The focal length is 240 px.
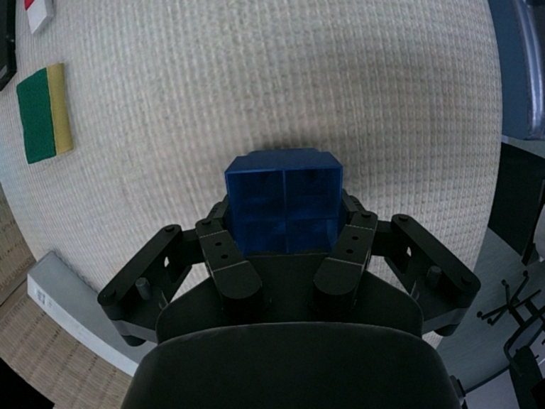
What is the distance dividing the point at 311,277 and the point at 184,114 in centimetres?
17.0

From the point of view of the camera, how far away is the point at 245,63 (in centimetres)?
16.5

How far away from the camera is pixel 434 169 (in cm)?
18.9

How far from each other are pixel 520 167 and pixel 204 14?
482mm

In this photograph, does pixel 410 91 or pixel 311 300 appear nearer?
pixel 311 300

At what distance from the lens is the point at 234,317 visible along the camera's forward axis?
6.1 centimetres

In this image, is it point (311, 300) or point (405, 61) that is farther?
point (405, 61)

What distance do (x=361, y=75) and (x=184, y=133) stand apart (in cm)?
15.6

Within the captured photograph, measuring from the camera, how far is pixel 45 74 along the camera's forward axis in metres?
0.133

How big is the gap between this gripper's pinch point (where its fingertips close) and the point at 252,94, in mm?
94

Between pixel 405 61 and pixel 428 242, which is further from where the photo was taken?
pixel 405 61

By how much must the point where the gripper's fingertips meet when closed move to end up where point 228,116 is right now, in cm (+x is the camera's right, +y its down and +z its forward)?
(-4.5, -7.3, 2.7)

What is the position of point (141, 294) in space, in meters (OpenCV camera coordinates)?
(-0.048, 0.033, 0.075)

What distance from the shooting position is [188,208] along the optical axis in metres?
0.219

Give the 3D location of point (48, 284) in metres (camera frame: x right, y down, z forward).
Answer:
(-0.322, 0.115, 0.221)

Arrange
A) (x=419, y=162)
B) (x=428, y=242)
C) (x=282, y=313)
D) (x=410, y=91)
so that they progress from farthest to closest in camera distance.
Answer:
(x=419, y=162), (x=410, y=91), (x=428, y=242), (x=282, y=313)

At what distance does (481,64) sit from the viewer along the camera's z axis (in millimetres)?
139

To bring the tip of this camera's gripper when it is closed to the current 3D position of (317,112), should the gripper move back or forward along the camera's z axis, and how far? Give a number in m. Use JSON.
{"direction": "forward", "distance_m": 0.023}

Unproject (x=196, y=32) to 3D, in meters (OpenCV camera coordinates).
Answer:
(-0.062, -0.140, 0.152)

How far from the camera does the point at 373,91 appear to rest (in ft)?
0.552

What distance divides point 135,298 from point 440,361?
92 mm

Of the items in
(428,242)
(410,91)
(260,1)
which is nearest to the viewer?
(428,242)

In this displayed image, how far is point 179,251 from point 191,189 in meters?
0.111

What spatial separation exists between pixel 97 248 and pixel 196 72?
9.78 inches

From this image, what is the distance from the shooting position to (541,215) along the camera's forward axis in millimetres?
195

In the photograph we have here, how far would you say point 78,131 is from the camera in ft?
0.612

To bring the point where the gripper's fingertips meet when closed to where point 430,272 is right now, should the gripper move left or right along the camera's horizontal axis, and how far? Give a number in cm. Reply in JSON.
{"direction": "right", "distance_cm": 4.7}
